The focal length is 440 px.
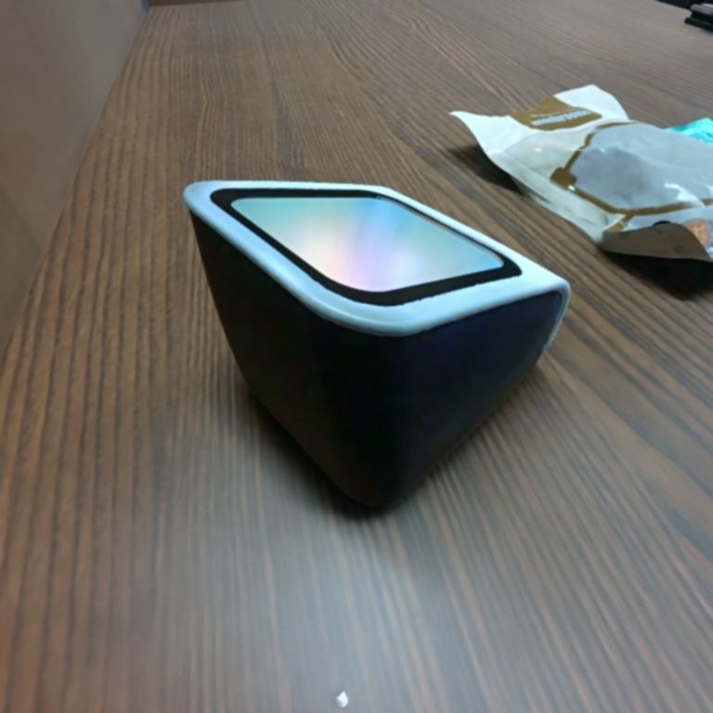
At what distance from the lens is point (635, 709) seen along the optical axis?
0.383ft

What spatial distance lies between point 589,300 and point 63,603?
25.3cm

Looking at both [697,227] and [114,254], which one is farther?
[114,254]

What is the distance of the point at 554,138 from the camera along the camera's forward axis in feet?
0.981

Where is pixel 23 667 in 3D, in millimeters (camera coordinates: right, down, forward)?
(-95, 89, 125)

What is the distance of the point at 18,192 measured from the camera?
0.243m

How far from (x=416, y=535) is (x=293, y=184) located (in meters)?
0.128

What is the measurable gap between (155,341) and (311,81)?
1.264ft

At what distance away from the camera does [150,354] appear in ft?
0.674

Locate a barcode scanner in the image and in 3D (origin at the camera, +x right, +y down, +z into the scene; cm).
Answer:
[382, 286], at (1.0, -2.7, 17.1)

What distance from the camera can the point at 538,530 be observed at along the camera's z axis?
0.149 m

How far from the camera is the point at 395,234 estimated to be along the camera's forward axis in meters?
0.171

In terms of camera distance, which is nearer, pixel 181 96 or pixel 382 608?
pixel 382 608

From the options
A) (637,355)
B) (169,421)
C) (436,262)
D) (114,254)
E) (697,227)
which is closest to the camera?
(436,262)

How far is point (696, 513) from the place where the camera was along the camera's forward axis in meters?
0.152

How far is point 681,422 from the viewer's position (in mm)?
176

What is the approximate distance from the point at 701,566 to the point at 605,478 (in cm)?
3.6

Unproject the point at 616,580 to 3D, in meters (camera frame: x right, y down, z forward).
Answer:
(0.082, 0.071, 0.138)
